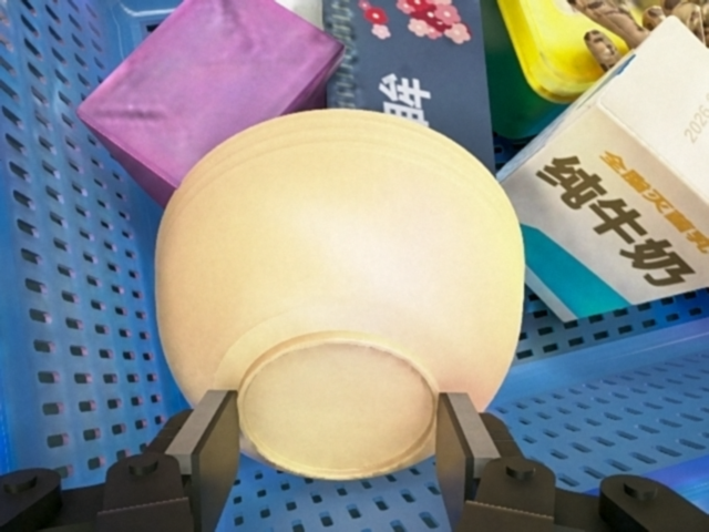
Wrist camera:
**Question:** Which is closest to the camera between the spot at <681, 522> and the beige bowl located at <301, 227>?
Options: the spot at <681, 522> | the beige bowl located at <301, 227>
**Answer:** the spot at <681, 522>

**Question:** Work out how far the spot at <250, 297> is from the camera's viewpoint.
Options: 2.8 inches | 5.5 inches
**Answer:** 5.5 inches

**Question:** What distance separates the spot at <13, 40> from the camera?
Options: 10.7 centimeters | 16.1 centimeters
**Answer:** 16.1 centimeters

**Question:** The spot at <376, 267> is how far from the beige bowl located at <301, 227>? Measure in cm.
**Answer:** 1.9 centimeters.

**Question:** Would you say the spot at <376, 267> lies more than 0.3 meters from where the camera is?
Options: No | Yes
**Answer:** No

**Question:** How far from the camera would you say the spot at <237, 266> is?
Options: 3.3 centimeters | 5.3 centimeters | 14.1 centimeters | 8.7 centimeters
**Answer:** 14.1 centimeters

